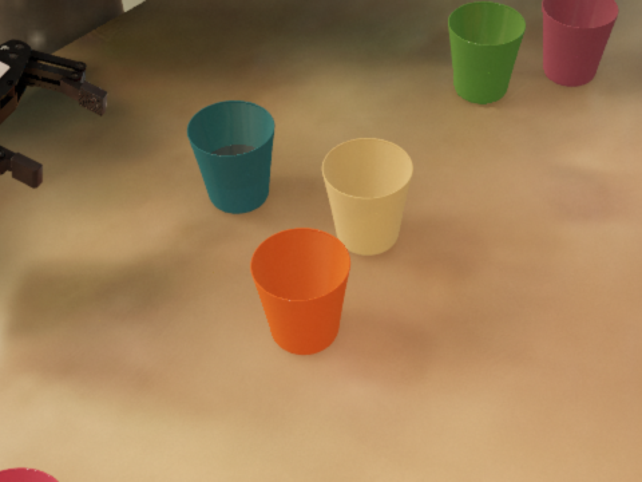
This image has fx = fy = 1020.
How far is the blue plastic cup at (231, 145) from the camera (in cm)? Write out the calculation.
Real size ≈ 10.4 cm
Endpoints: (231, 100), (231, 212)
Size in pixels = 212 − 100 = 112 px
Distance from the camera = focal length × real size / size in pixels = 1020 × 10.4 / 112 = 94.7 cm
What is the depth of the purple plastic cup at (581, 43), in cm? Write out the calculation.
Real size ≈ 6.6 cm
Endpoints: (543, 43), (606, 43)
Size in pixels = 606 − 543 = 63 px
Distance from the camera = focal length × real size / size in pixels = 1020 × 6.6 / 63 = 106.9 cm
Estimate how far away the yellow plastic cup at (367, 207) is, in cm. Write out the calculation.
Real size ≈ 10.5 cm
Endpoints: (367, 138), (367, 255)
Size in pixels = 255 − 138 = 117 px
Distance from the camera = focal length × real size / size in pixels = 1020 × 10.5 / 117 = 91.5 cm
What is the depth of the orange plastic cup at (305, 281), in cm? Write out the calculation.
Real size ≈ 10.2 cm
Endpoints: (288, 229), (327, 346)
Size in pixels = √((327 − 288)² + (346 − 229)²) = 123 px
Distance from the camera = focal length × real size / size in pixels = 1020 × 10.2 / 123 = 84.6 cm
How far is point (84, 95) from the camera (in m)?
0.701
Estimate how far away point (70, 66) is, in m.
0.706
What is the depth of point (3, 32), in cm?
118.0
